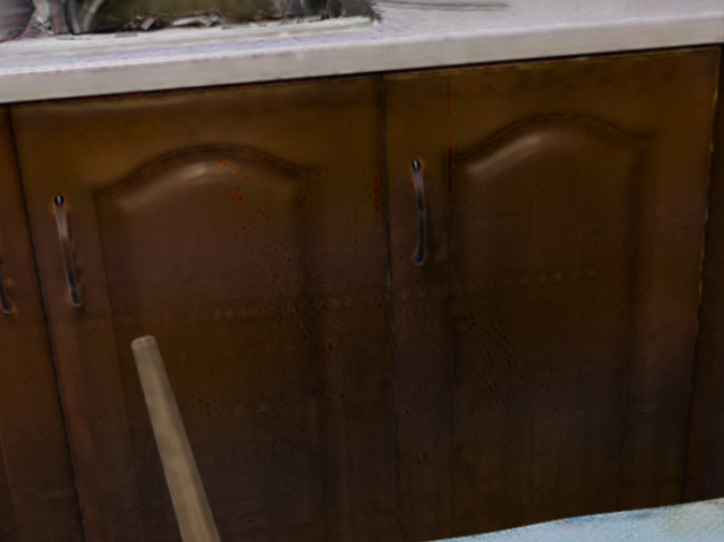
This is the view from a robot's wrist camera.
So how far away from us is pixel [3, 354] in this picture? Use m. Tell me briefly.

Close to 1.21 m.

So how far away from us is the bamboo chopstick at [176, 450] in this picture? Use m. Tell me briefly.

Close to 0.19 m.

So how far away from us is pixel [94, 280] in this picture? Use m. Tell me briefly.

Close to 1.19 m.

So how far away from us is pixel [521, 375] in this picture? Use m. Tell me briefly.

Close to 1.32 m.

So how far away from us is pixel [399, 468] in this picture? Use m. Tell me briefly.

Close to 1.35 m.

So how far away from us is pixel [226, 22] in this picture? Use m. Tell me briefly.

Close to 1.18 m.

